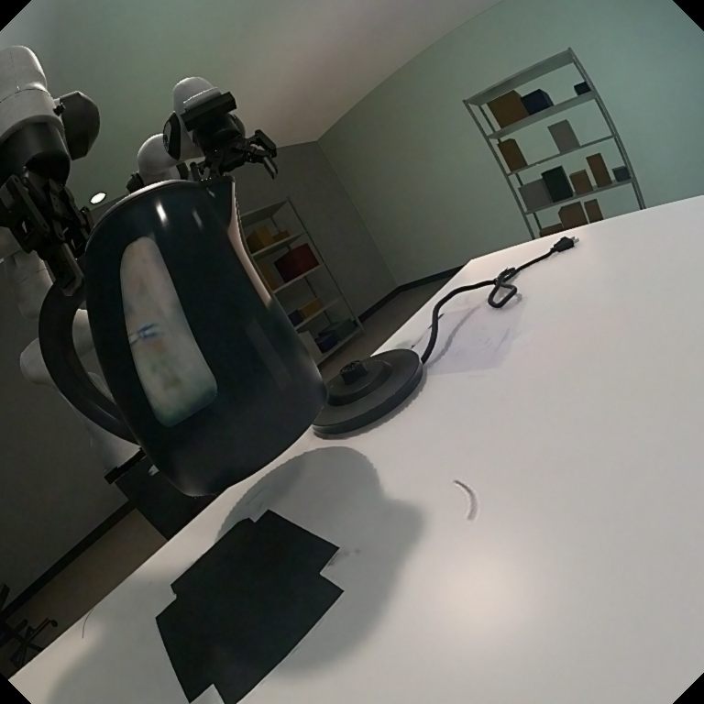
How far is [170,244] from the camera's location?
16.7 cm

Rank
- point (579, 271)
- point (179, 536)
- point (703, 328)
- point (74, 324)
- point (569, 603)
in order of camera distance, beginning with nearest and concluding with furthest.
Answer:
point (569, 603), point (703, 328), point (179, 536), point (579, 271), point (74, 324)

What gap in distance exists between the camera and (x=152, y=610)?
0.175m

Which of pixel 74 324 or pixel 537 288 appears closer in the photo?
pixel 537 288

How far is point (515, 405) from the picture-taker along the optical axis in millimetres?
219

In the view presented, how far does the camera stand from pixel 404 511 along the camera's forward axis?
0.186 metres

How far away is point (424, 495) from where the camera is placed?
19.0cm

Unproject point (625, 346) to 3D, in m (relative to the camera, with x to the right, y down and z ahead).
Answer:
(0.212, -0.004, 0.192)

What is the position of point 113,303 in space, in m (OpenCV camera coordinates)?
(-0.142, -0.029, 0.158)

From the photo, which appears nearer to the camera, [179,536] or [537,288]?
[179,536]

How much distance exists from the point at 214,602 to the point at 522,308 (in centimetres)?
42.4

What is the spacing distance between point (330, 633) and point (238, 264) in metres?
0.224

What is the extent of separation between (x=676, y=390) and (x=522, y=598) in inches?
6.04

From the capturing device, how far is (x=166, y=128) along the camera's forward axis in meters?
0.479

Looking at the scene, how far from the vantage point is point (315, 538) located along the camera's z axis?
0.199 m

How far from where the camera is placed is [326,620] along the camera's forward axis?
0.133 metres

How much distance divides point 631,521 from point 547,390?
12.7 centimetres
